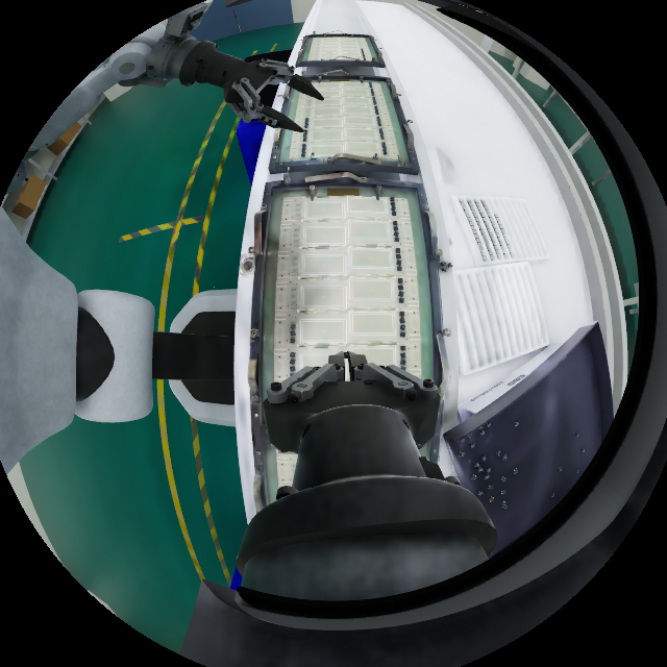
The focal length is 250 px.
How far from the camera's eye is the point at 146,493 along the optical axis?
3.157 feet

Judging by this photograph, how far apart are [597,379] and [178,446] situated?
1580 mm

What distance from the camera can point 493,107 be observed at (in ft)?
1.397

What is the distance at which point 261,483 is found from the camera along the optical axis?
269mm

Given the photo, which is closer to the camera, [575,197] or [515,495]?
[515,495]

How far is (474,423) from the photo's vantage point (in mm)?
259

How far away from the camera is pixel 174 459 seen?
98.8 cm

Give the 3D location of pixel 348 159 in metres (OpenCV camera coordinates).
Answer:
(0.024, -0.275, 0.322)

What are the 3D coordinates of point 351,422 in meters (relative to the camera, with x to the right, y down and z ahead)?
(0.006, 0.030, 0.080)

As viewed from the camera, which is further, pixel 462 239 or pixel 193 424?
pixel 193 424

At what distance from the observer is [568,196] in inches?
14.42

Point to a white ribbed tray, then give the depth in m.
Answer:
(505,239), 0.362 m

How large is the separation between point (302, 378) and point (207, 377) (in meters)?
0.590

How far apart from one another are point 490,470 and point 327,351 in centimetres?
30.1

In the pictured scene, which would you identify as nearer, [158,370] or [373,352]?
[373,352]

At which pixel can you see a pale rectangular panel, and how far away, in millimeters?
(344, 329), 305 millimeters

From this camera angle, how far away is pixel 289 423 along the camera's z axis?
0.106 m

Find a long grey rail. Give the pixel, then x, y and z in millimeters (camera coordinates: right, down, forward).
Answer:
[587,231], at (634, -254, 337)

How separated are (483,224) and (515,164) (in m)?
0.298

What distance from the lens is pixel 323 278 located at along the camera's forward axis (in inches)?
12.35

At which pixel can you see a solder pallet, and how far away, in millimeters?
[279, 143], 332 millimeters
